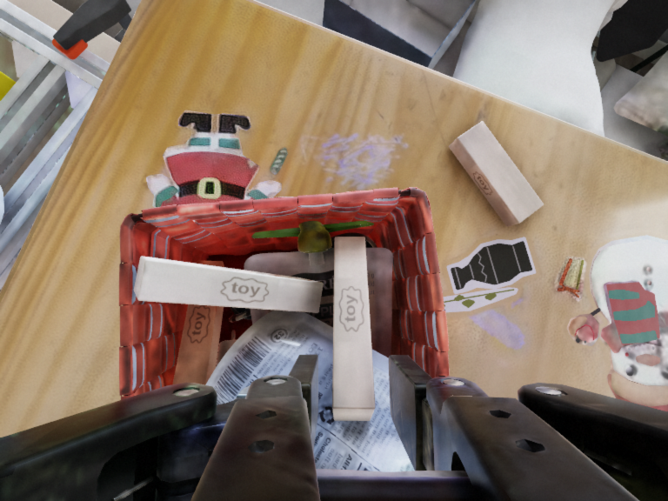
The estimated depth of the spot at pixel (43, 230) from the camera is 21 centimeters.
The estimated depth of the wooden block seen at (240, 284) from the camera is 13 centimeters.
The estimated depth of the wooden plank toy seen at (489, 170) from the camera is 23 centimeters.
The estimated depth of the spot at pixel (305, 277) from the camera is 17 centimeters.
